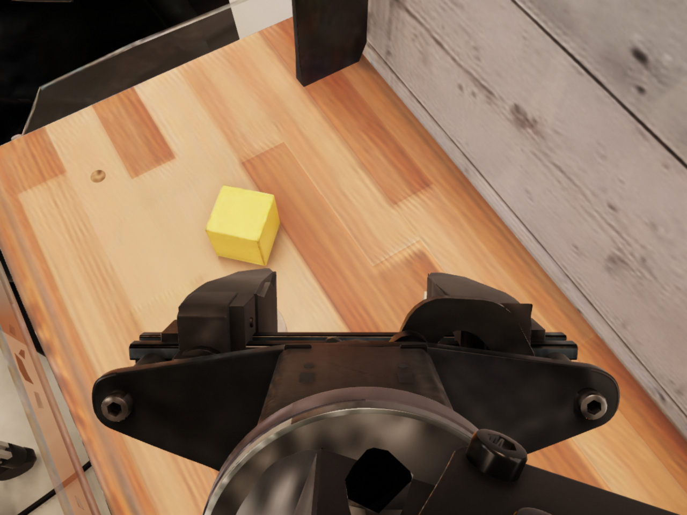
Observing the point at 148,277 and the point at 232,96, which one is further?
the point at 232,96

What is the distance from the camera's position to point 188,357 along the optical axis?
123 mm

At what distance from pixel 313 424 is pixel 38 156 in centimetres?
34.8

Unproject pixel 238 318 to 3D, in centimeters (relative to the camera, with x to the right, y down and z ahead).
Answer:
(-2.3, 1.3, 12.8)

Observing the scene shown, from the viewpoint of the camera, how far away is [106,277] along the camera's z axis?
0.317m

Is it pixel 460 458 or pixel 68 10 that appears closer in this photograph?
pixel 460 458

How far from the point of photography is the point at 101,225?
0.330 m

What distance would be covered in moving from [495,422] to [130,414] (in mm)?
71

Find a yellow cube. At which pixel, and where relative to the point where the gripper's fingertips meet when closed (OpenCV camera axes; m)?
[254,228], offset (-0.047, -0.029, 0.118)

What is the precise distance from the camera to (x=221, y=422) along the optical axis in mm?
114

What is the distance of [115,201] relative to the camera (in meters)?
0.337

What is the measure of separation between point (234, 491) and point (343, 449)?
1.3cm

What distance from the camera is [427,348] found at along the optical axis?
4.34 inches

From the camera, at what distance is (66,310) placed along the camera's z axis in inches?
12.15

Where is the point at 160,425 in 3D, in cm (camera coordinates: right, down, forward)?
(-3.6, 3.3, 11.4)

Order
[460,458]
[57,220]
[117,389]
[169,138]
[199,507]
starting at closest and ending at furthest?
[460,458] < [117,389] < [199,507] < [57,220] < [169,138]

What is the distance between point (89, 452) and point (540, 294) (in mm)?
239

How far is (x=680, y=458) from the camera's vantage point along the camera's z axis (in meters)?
0.274
